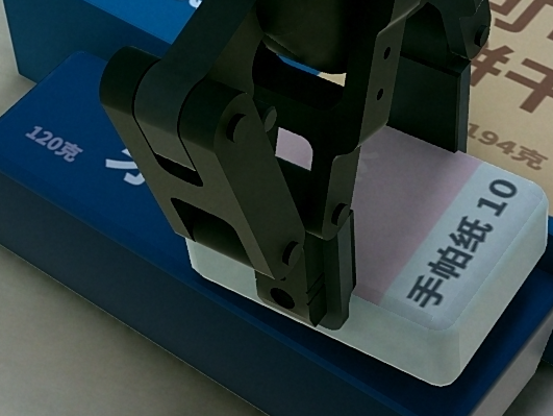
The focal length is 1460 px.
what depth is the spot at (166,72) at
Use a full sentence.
The z-distance from the camera to the spot at (166,72) is 24.7 cm.

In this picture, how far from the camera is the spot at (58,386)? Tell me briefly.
The depth of the spot at (58,386) is 40.3 cm.

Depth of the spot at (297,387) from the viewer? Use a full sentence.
The distance between the lens and the spot at (297,387) is 37.1 cm.

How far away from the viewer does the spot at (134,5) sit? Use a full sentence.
Looking through the camera, the spot at (134,5) is about 43.0 cm away.

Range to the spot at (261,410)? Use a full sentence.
The distance from the camera to the spot at (261,410) is 38.9 cm.

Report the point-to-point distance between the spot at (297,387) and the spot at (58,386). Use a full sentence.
The distance from the spot at (297,387) to the spot at (58,386) is 7.3 cm.

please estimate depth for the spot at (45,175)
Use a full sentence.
As far as I can tell, the spot at (45,175) is 40.2 cm from the camera.

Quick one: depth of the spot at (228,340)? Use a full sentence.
As far as I can tell, the spot at (228,340) is 37.9 cm from the camera.

